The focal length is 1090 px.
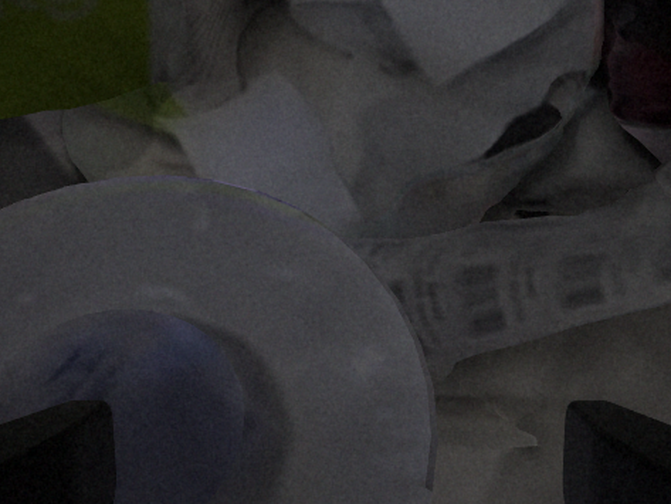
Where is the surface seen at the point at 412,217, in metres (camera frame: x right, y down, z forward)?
(0.025, -0.011, 0.351)

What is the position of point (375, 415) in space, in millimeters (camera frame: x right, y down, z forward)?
(6, 23, 154)

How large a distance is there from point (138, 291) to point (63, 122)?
24.8cm

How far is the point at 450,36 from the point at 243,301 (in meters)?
0.244

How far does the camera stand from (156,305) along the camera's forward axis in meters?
0.166

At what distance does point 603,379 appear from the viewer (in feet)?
1.076

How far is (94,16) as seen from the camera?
35.2 cm

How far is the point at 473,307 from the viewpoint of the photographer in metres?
0.303

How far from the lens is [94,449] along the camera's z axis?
105mm

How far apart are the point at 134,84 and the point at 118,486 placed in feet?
0.602

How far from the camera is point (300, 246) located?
0.171 m

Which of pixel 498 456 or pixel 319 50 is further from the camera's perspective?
pixel 319 50

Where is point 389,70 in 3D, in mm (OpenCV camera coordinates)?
(20, -66, 397)

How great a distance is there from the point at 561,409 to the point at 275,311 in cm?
18.0

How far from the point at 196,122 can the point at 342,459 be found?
0.730ft

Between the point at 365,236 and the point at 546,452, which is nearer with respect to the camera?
the point at 546,452

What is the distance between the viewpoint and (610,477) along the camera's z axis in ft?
0.304

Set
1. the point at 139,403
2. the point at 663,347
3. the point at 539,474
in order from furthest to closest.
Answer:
1. the point at 663,347
2. the point at 539,474
3. the point at 139,403

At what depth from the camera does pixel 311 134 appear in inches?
14.23

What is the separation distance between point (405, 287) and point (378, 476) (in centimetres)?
16.8

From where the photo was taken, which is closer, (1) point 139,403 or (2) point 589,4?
(1) point 139,403

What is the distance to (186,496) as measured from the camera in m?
0.223

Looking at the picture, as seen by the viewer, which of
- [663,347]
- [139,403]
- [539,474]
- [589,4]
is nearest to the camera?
[139,403]
